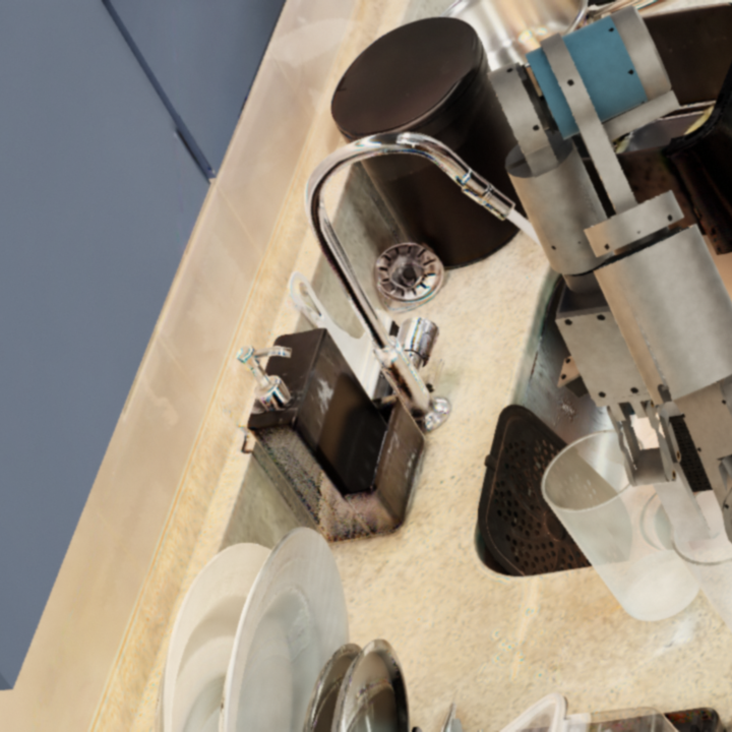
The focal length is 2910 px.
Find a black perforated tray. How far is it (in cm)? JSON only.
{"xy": [511, 421], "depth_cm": 249.8}
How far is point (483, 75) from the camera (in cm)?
262.1
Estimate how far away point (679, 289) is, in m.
1.803
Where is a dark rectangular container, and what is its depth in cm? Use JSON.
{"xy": [336, 418], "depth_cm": 243.6}
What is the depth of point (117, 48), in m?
1.743
